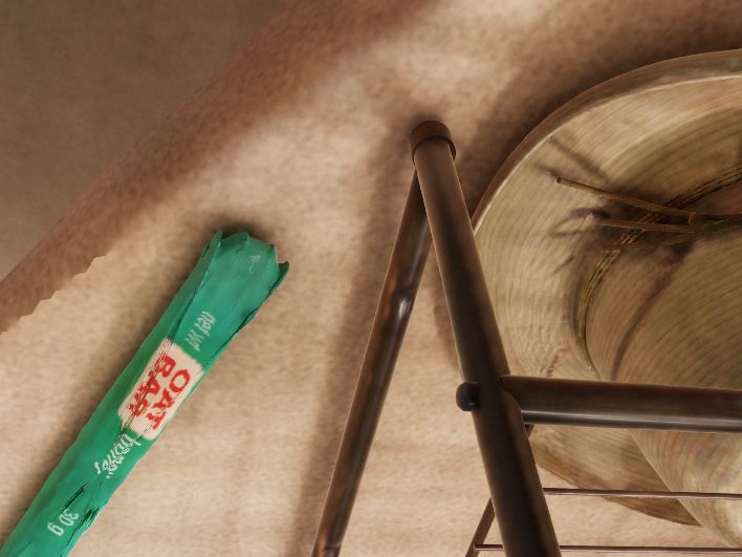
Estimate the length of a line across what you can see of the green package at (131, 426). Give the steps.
Real size ≈ 2.9 cm
Opposite edges: (100, 403), (153, 443)
Size in the image = √((153 − 100)² + (443 − 403)²) = 66 px
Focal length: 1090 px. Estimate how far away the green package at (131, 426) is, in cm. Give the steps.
Distance from the camera = focal length × real size / size in the image = 1090 × 2.9 / 66 = 47.9 cm
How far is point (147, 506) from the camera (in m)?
0.544
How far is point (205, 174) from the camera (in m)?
0.415
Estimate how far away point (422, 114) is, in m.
0.409
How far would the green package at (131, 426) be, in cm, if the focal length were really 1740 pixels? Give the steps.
Distance from the camera = focal length × real size / size in the image = 1740 × 2.9 / 66 = 76.5 cm
